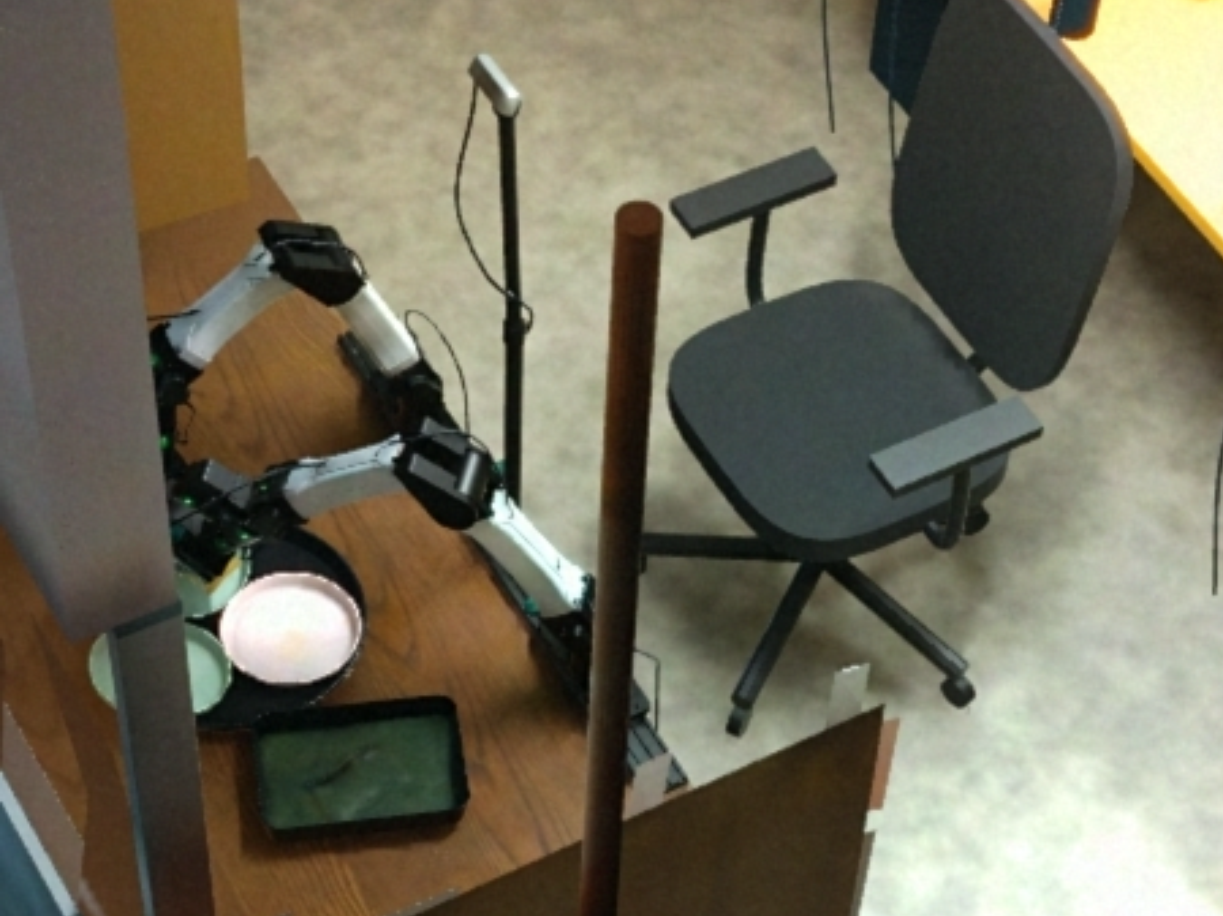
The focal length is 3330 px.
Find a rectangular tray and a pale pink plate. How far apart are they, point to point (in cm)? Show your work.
Rectangular tray: pixel (338, 789), depth: about 430.9 cm
Pale pink plate: pixel (289, 648), depth: about 444.4 cm
Gap across the image: about 20.1 cm
Depth gap = 444.4 - 430.9 = 13.5 cm
Straight-line distance = sqrt(gap across the image^2 + depth gap^2) = sqrt(20.1^2 + 13.5^2) = 24.2 cm
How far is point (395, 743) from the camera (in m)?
4.36
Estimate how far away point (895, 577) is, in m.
5.58
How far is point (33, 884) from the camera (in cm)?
384.6
